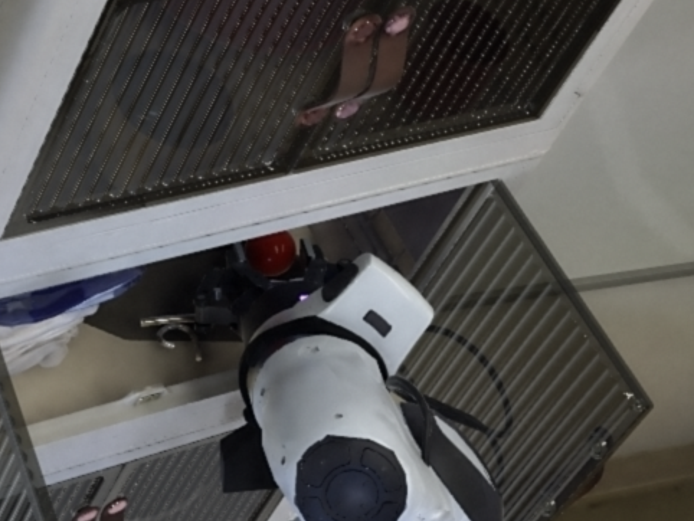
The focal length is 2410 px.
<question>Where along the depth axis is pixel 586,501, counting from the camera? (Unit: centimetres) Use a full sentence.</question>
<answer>The distance between the lens and pixel 586,501 is 310 cm.</answer>
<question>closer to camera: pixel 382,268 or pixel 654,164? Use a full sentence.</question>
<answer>Looking at pixel 382,268 and pixel 654,164, the camera sits closer to pixel 382,268.</answer>
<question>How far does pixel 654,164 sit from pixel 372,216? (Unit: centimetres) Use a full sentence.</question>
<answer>The straight-line distance between pixel 372,216 and pixel 654,164 is 66 cm.</answer>
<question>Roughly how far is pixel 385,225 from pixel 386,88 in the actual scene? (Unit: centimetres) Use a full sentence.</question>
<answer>The actual distance between pixel 385,225 and pixel 386,88 is close to 41 cm.</answer>
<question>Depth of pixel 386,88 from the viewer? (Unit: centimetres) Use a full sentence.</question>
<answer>Pixel 386,88 has a depth from the camera of 136 cm.</answer>
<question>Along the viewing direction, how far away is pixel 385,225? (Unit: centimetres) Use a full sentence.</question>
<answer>Along the camera's viewing axis, pixel 385,225 is 176 cm out.</answer>
